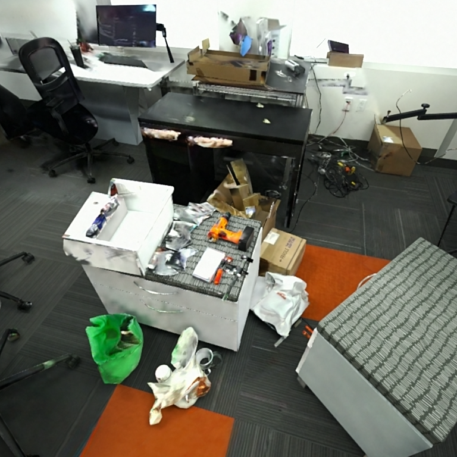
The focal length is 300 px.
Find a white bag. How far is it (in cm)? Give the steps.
Pixel: (180, 389)
Edge pixels: (158, 367), (201, 396)
Size in the image = √((201 - 158)² + (396 - 367)²) = 52 px
Physical size ≈ 24.5 cm
Distance from the camera = focal length · physical size / size in the image = 300 · 24.5 / 52 = 141.3 cm
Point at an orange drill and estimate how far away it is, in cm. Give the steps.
Pixel: (240, 237)
Edge pixels: (215, 223), (249, 246)
Size in the image = √((249 - 215)² + (246 - 223)²) = 41 px
Physical size ≈ 19.8 cm
Distance from the camera = focal length · physical size / size in the image = 300 · 19.8 / 41 = 144.9 cm
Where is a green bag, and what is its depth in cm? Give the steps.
Pixel: (108, 344)
Edge pixels: (109, 314), (126, 377)
Size in the image = √((126 - 109)² + (377 - 314)²) = 65 px
Physical size ≈ 32.2 cm
Distance from the camera = focal length · physical size / size in the image = 300 · 32.2 / 65 = 148.6 cm
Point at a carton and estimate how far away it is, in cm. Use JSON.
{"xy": [388, 143], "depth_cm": 275.3}
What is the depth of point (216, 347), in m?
1.661
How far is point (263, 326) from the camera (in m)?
1.750
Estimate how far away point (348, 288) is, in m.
1.943
